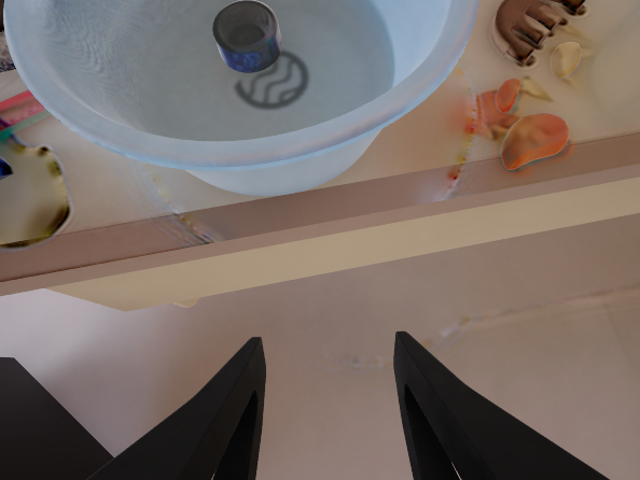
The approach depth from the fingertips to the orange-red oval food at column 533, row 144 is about 21.3 centimetres.
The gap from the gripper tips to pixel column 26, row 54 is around 23.9 centimetres.
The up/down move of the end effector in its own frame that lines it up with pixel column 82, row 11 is 10.2 centimetres up.
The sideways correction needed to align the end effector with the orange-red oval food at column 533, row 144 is 17.1 centimetres right.
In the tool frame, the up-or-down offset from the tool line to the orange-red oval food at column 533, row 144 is 1.1 centimetres up.
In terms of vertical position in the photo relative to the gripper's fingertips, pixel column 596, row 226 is further up.
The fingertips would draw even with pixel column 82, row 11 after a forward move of 23.3 centimetres.
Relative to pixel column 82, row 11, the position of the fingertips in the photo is lower.
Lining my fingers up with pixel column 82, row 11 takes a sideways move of 16.8 centimetres left.
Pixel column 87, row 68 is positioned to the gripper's left.
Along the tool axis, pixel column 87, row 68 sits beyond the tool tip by 20.2 centimetres.
